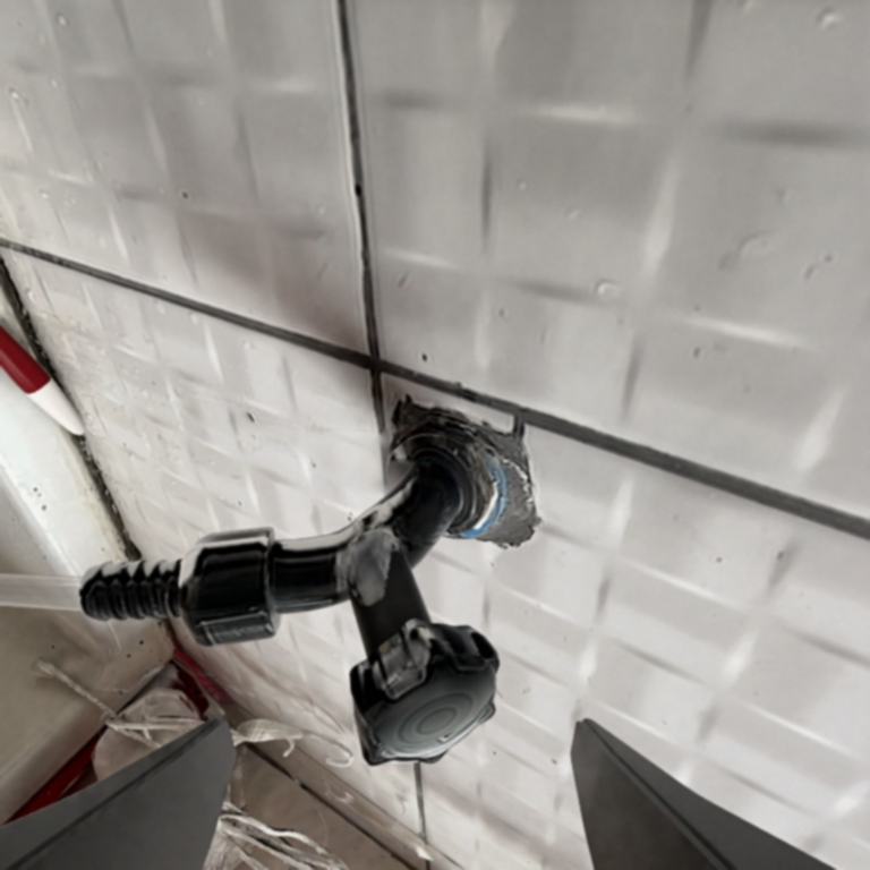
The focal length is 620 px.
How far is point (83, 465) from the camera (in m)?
0.36
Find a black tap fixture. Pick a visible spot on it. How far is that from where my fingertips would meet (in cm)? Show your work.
Where the fingertips would meet: pixel (403, 734), depth ≈ 11.6 cm
Black tap fixture: pixel (443, 687), depth ≈ 11.4 cm
Ahead = object depth − fingertip depth = 11.4 − 11.6 = -0.2 cm
Right of the fingertips ≈ 0.8 cm
Down from the fingertips ≈ -1.0 cm
Total distance = √(ahead² + right² + down²) = √((-0.2)² + 0.8² + (-1.0)²) = 1.3 cm
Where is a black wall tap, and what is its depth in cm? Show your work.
Location: (440, 496)
Opposite edges: (189, 634), (523, 450)
Apparent span = √((523 − 189)² + (634 − 450)²) = 381 px
True span ≈ 9.4 cm
Depth = focal length × true span / apparent span = 620 × 9.4 / 381 = 15.3 cm
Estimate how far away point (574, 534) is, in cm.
17.4
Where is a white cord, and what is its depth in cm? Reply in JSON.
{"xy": [307, 839], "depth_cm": 32.4}
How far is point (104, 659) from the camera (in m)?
0.42
